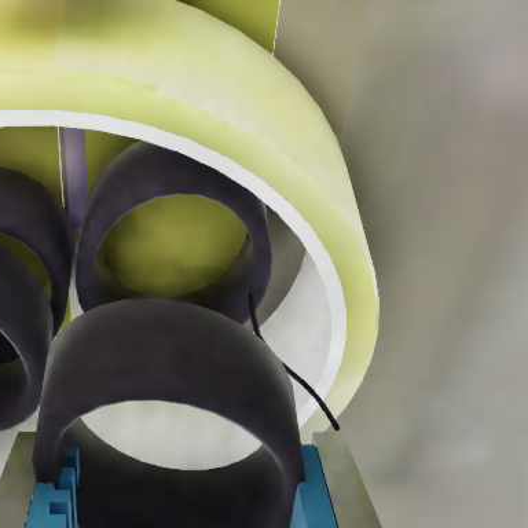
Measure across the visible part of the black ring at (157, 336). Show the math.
Physical size ≈ 2.8 cm
Opposite edges: (38, 413), (296, 413)
Size in the image = 296 - 38 = 258 px
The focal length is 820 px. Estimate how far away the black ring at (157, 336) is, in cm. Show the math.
Distance = focal length · physical size / size in the image = 820 · 2.8 / 258 = 8.9 cm
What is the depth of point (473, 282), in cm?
13.9
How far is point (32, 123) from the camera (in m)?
0.089
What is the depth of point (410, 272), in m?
0.138
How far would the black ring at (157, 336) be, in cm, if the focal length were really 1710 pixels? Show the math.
Distance = focal length · physical size / size in the image = 1710 · 2.8 / 258 = 18.6 cm
